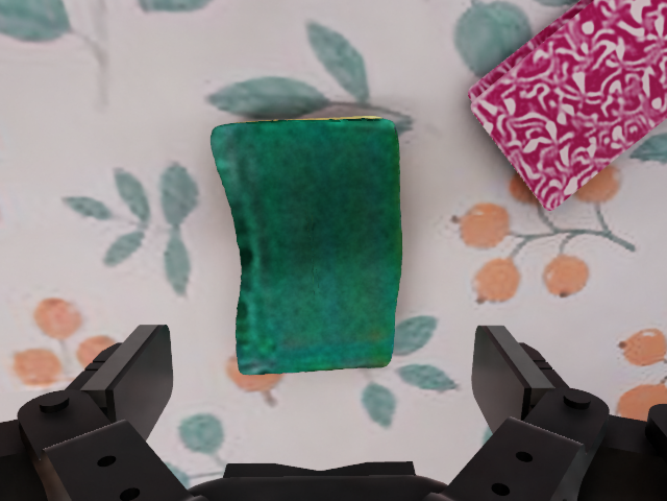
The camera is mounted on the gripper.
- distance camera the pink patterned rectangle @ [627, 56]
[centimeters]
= 19.9
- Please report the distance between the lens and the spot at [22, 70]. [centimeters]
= 20.7
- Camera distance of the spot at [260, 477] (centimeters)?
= 8.2
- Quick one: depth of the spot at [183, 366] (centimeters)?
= 24.0
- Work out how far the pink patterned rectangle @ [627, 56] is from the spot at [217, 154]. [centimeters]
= 16.4
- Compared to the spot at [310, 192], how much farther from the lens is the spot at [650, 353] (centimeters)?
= 5.2
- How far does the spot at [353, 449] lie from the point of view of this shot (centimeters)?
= 25.2
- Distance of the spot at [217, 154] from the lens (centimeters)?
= 18.4
